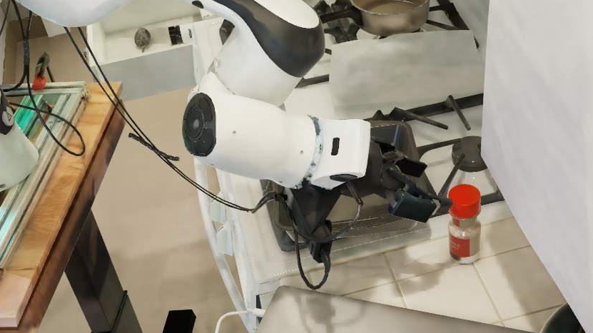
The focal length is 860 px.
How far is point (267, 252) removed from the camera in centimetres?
126.1

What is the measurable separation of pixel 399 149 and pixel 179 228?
1.437 meters

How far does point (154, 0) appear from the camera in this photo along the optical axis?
211.7cm

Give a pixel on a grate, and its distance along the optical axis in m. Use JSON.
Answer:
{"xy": [447, 10], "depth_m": 1.698}

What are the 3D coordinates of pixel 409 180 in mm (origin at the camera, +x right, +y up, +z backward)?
(139, -18, -1051)

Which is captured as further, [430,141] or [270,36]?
[430,141]

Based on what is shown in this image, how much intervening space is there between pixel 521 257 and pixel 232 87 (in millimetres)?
484

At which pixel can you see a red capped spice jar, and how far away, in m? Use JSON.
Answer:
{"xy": [469, 233], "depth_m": 1.146}

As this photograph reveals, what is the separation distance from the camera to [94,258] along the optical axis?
1.667 metres

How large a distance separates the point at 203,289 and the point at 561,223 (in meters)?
1.721

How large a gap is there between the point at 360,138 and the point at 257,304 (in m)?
0.520

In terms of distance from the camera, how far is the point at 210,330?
2.344m

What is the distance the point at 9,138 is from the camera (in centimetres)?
147.8

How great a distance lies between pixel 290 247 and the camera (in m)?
1.252

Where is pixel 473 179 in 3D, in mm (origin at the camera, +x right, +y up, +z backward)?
(286, -21, -1374)

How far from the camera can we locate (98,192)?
2851 mm

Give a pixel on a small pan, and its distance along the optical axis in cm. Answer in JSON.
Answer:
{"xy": [377, 11], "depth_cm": 169.8}

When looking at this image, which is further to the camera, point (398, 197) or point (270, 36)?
point (398, 197)

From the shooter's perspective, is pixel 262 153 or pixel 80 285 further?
pixel 80 285

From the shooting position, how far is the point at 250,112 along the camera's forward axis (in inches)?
36.82
